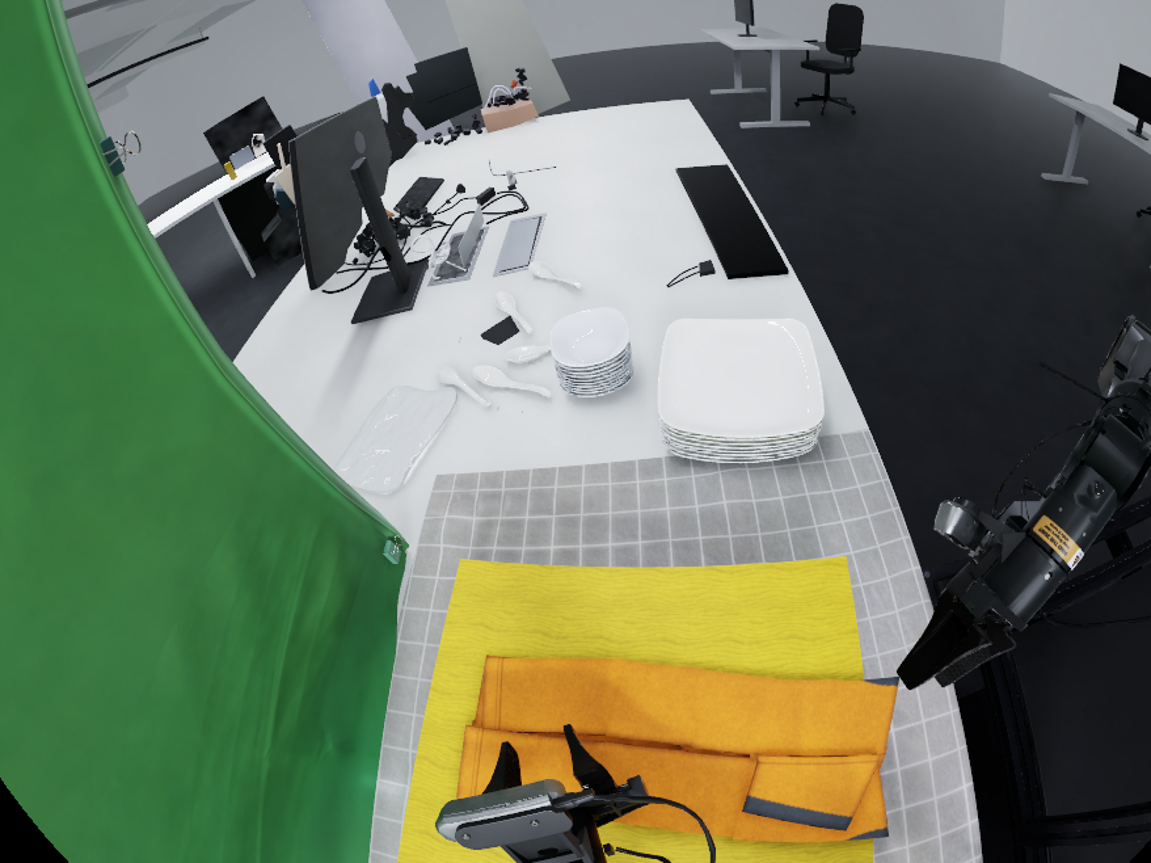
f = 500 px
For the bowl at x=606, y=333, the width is 12.6 cm.
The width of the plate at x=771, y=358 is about 23.8 cm.
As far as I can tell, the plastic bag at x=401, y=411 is 83.5 cm from the camera.
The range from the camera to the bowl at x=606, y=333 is 81.8 cm.
